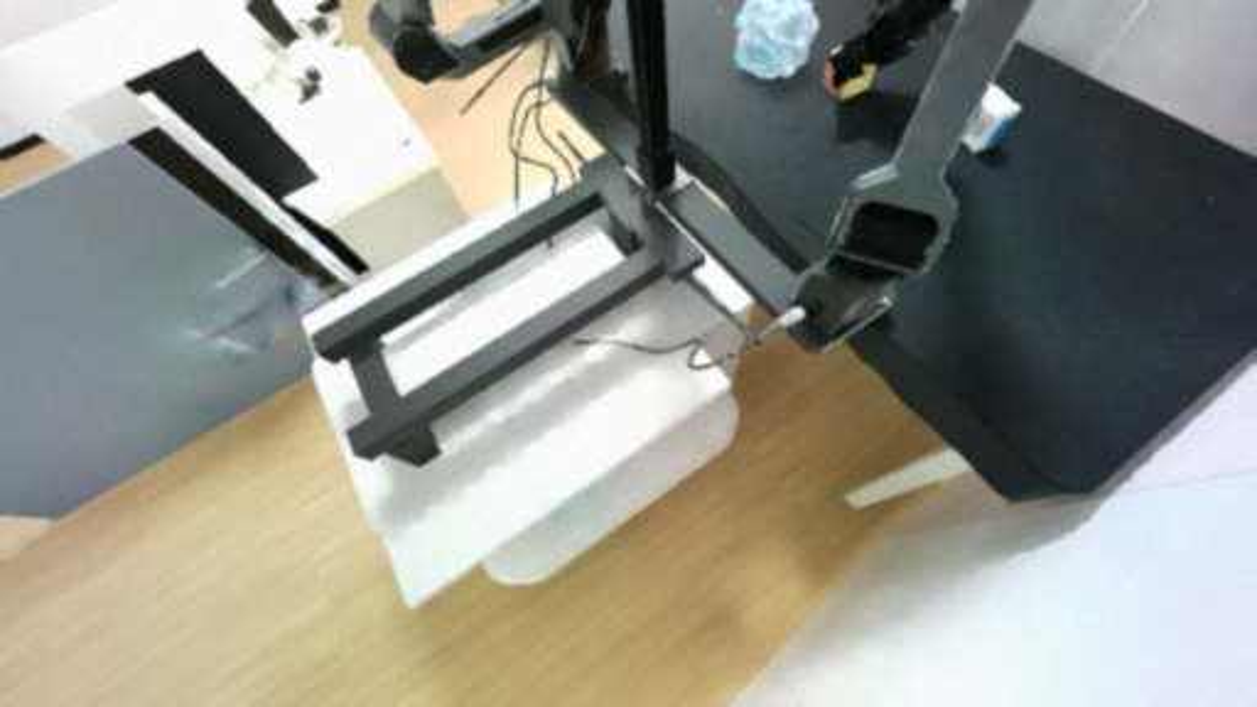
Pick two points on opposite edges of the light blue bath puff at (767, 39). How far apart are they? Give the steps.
Actual size ≈ 12.5 cm
Edge pixels: (736, 39), (812, 39)
Size in the image = 812 − 736 = 76 px
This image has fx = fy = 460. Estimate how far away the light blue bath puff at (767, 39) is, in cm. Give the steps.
Distance from the camera = focal length × actual size ÷ size in the image = 460 × 12.5 ÷ 76 = 75.7 cm
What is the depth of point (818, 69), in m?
0.827
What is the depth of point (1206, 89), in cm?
65.6
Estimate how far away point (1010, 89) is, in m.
0.755
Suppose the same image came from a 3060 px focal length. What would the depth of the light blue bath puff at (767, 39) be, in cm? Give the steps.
Distance from the camera = focal length × actual size ÷ size in the image = 3060 × 12.5 ÷ 76 = 503.3 cm
